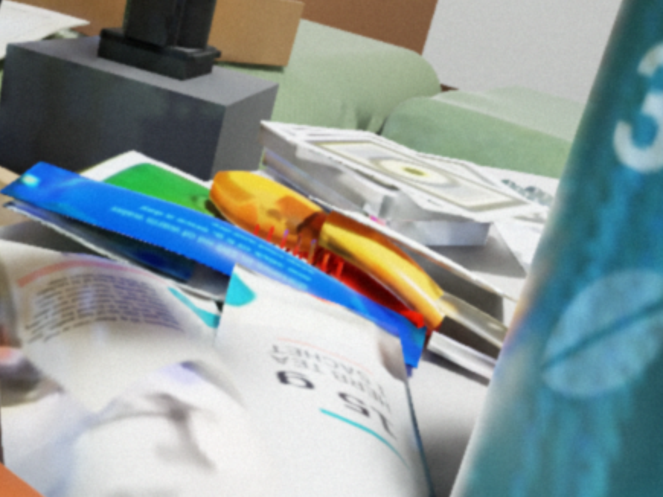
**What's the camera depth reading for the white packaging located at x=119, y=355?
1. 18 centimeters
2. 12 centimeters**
2.

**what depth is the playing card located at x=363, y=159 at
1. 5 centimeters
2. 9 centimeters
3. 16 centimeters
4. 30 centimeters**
4.

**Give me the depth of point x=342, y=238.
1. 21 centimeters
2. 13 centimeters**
1.

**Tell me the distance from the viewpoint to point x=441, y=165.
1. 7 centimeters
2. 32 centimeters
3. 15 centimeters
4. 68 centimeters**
2.

